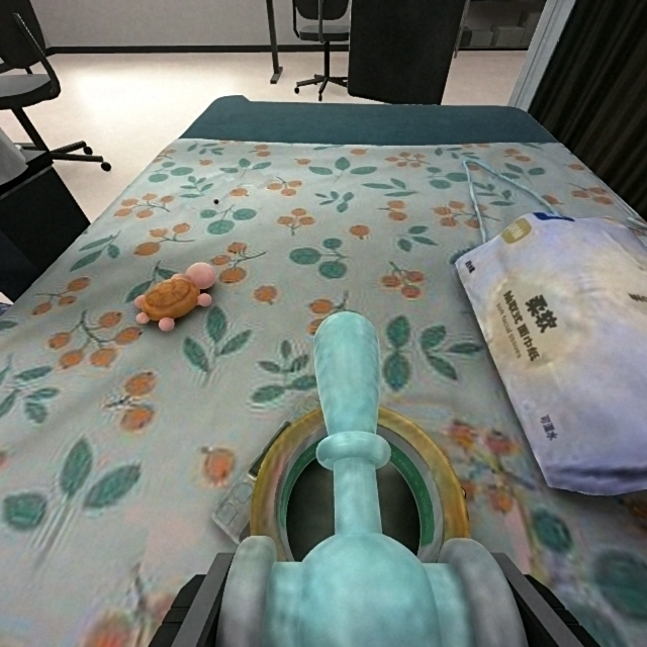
In this image, is the toy turtle near (x=176, y=296) over 0.2 meters away from the camera?
yes
how about pixel (x=303, y=591), is it farther than 0.04 meters from the camera
yes
What is the distance between the toy turtle near (x=176, y=296) and the light blue toy hammer near (x=470, y=587), measured point to point?
approximately 0.287 meters
